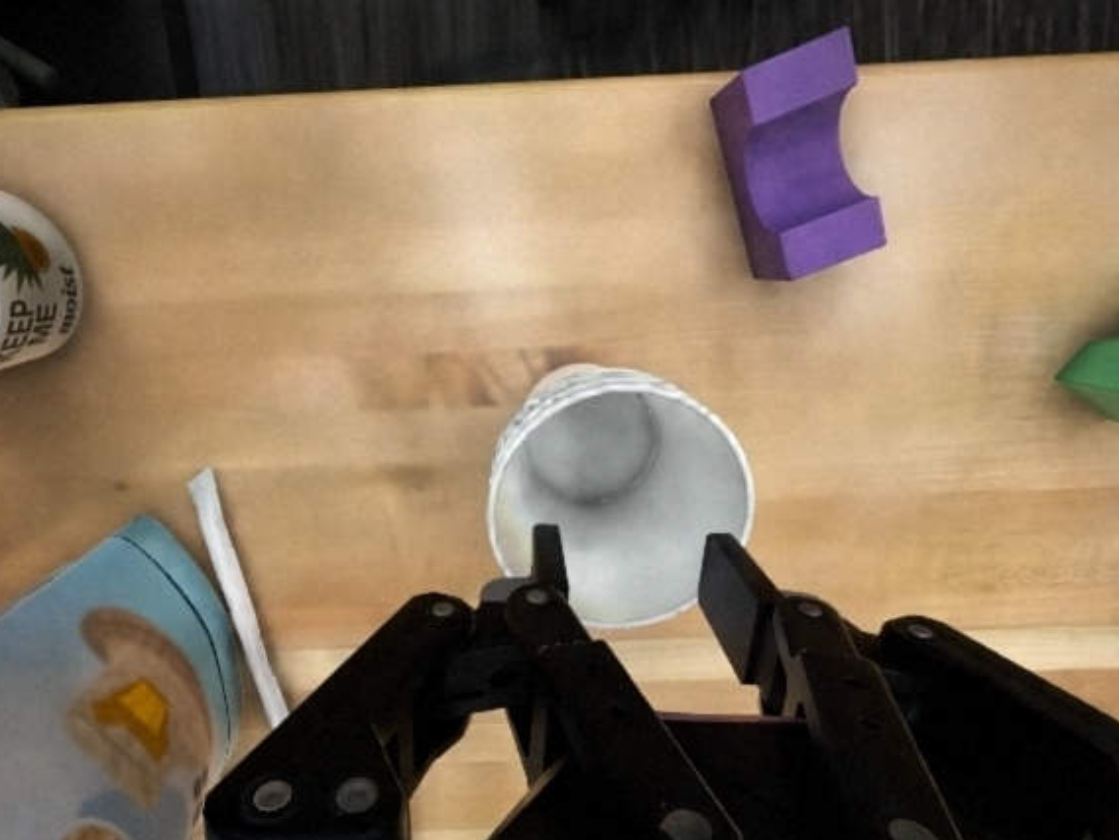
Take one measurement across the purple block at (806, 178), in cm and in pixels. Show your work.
Real span ≈ 7.5 cm
Endpoints: (776, 55), (828, 267)
Span in the image = sqrt((828 - 776)^2 + (267 - 55)^2) = 218 px
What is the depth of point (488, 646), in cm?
11.5
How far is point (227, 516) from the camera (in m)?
0.311
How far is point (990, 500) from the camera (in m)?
0.302
